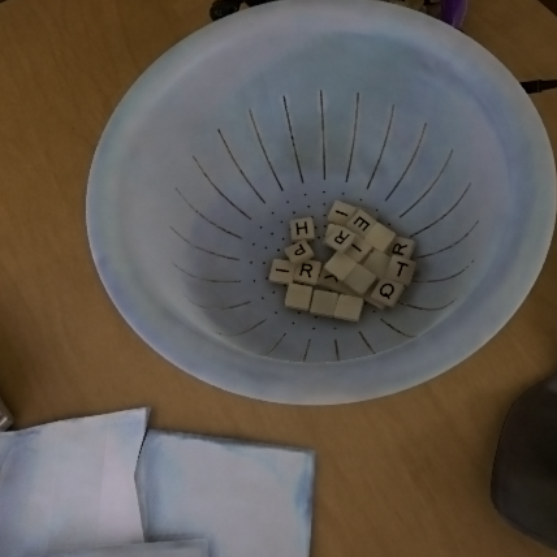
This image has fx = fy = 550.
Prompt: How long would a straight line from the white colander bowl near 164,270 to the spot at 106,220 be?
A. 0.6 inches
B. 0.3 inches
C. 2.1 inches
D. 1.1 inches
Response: C.

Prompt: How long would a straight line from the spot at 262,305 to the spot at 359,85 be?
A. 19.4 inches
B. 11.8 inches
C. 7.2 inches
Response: C.

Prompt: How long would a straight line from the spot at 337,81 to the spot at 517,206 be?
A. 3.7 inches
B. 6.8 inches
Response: B.

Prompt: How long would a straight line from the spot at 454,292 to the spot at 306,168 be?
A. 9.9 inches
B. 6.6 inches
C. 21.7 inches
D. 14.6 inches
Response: B.

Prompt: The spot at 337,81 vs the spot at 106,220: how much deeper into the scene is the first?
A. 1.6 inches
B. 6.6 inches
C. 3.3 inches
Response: C.

